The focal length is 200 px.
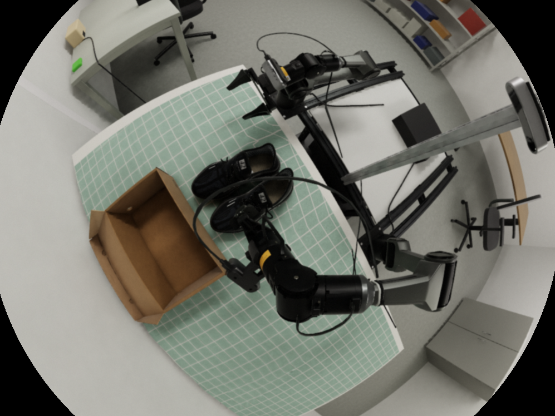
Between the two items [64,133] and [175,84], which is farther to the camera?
[175,84]

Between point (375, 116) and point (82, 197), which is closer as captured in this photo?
point (82, 197)

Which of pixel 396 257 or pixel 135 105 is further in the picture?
pixel 135 105

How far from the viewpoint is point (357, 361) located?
0.613m

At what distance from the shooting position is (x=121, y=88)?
3.930 ft

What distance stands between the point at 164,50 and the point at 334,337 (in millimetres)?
2331

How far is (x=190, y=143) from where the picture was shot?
22.23 inches

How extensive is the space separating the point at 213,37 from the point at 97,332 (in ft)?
7.306

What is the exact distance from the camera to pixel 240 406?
53.2cm

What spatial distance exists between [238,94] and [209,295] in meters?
0.669

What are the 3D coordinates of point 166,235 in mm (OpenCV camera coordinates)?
(-340, 84, 539)

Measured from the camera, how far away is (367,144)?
0.710 meters

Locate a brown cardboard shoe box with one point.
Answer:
(141, 243)

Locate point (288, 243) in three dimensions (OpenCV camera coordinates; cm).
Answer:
(3.4, 10.9, 59.4)

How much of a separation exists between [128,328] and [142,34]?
4.379ft

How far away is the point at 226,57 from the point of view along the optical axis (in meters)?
1.352

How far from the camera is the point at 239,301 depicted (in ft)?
1.848

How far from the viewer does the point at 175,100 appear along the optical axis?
56.1 cm
